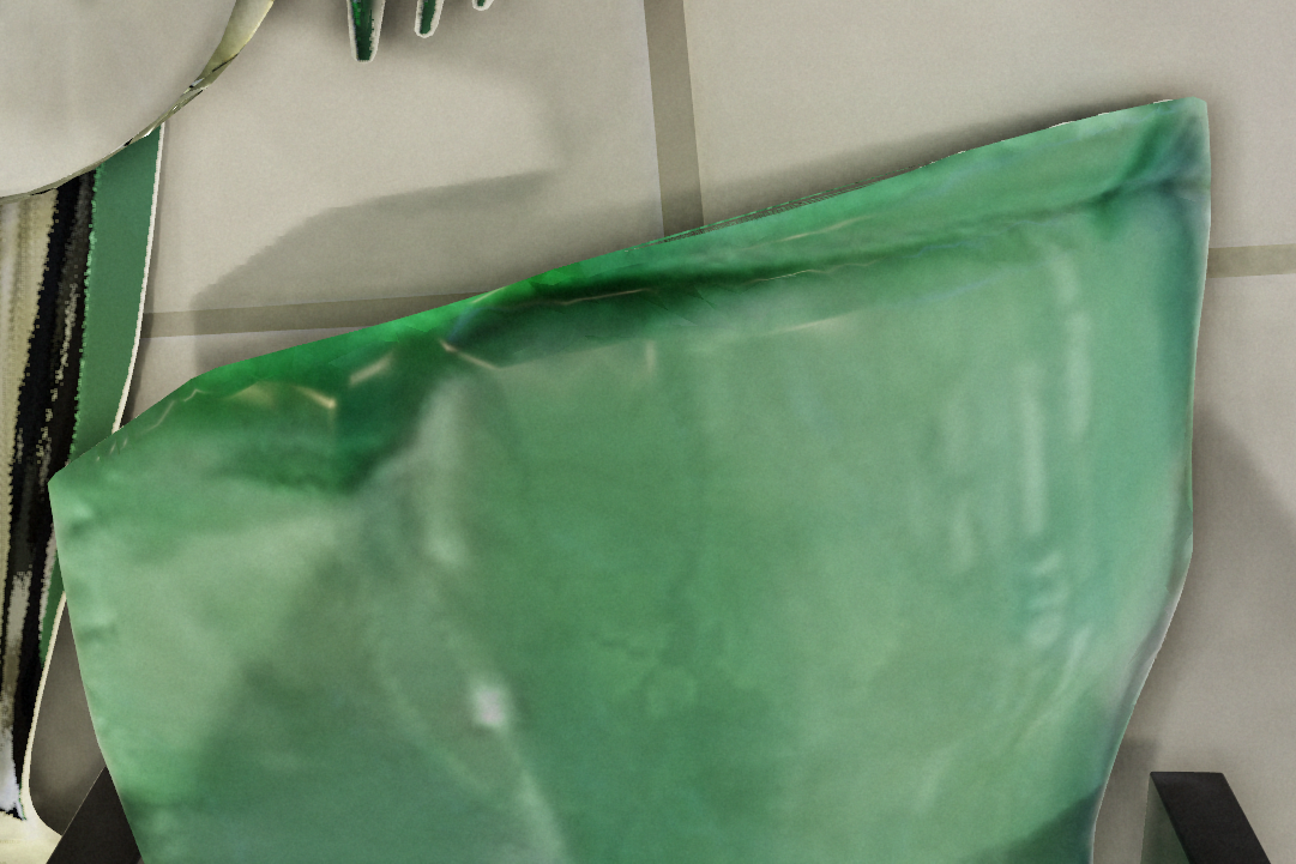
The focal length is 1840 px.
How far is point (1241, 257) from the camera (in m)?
0.144
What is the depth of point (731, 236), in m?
0.124
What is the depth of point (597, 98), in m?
0.137
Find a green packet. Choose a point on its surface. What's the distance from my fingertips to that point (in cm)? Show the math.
Where the fingertips would meet: pixel (671, 778), depth ≈ 17.9 cm
Green packet: pixel (958, 479), depth ≈ 13.0 cm
Ahead = object depth - fingertip depth = 13.0 - 17.9 = -4.9 cm
Right of the fingertips ≈ 2.1 cm
Down from the fingertips ≈ -3.4 cm
Total distance = √(ahead² + right² + down²) = √((-4.9)² + 2.1² + (-3.4)²) = 6.3 cm
